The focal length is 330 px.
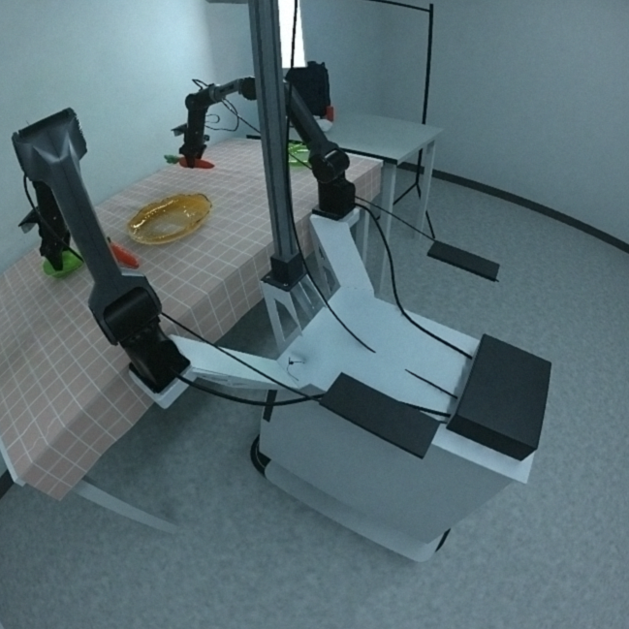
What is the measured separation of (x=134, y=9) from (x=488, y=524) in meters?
2.259

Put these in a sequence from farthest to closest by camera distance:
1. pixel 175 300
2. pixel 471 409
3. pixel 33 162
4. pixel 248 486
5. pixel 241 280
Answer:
pixel 248 486 → pixel 241 280 → pixel 175 300 → pixel 471 409 → pixel 33 162

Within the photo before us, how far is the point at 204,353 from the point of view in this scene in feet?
1.901

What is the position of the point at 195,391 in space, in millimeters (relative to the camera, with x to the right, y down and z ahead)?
(-513, 331, 1343)

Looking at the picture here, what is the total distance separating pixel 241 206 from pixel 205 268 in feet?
0.928

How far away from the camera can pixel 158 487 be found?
104.1 cm

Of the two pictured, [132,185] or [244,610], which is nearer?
[244,610]

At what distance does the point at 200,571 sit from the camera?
0.832 meters

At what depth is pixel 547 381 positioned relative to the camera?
506 mm

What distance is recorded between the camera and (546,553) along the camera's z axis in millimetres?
765

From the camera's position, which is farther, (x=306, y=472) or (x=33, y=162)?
(x=306, y=472)

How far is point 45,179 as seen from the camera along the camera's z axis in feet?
0.958

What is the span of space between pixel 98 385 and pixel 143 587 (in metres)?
0.884

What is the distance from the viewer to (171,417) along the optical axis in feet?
4.111

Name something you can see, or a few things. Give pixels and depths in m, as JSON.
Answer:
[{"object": "amber clear plate", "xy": [158, 212], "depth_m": 0.891}]

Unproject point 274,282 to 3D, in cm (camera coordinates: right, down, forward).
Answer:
(-7.9, -6.4, 65.8)

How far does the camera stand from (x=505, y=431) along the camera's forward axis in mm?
451

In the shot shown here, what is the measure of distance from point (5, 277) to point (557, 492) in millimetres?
2125
